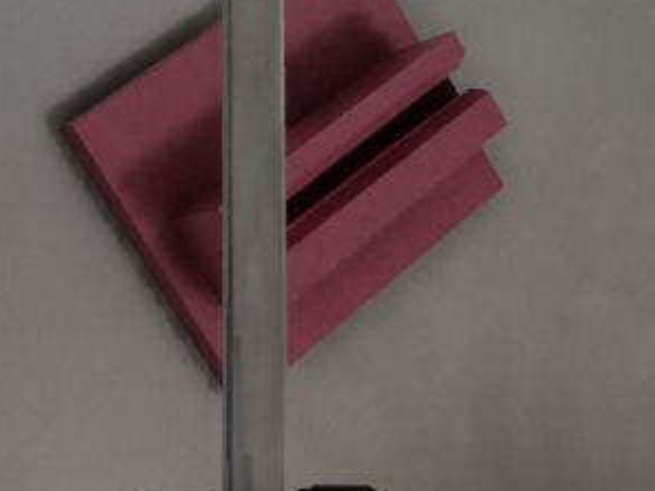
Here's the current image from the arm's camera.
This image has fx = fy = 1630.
does the camera sit more than 500 millimeters from the point at 209,432
A. Yes
B. No
Answer: B.
does the camera sit more than 850 millimeters from the point at 338,67
A. No
B. Yes
Answer: A.
does the camera sit more than 200 millimeters from the point at 349,36
A. No
B. Yes
Answer: B.
does the camera sit more than 900 millimeters from the point at 627,476
A. No
B. Yes
Answer: A.
does the camera sit more than 200 millimeters from the point at 602,14
A. No
B. Yes
Answer: B.
does the camera sit more than 300 millimeters from the point at 147,192
A. No
B. Yes
Answer: B.
